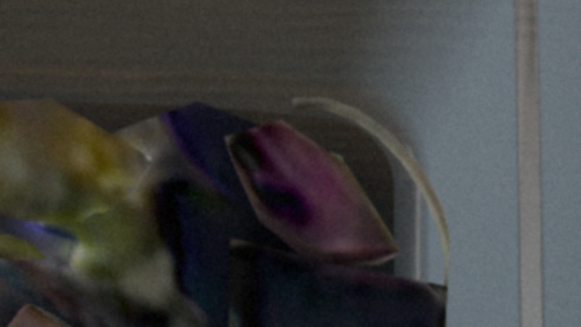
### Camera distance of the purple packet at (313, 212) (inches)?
About 14.9 in

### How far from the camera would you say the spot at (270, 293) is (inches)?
About 15.0 in

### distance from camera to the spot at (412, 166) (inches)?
About 14.9 in

